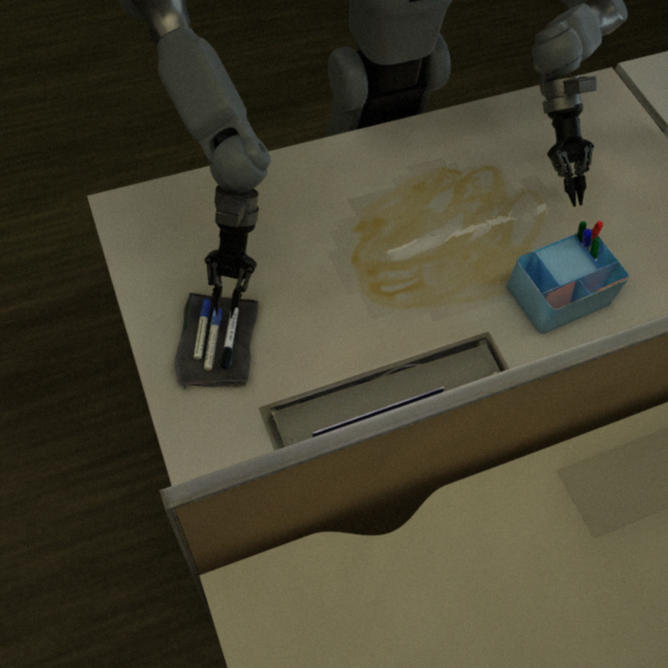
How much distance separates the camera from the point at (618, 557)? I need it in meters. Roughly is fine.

1.5

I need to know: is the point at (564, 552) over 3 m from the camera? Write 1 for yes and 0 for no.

0

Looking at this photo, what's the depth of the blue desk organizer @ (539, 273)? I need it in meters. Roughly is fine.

1.7

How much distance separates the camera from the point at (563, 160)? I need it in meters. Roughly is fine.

1.6

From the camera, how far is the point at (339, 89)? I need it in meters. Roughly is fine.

1.9

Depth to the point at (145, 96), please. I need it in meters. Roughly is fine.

3.0

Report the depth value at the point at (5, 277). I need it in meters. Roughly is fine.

2.6

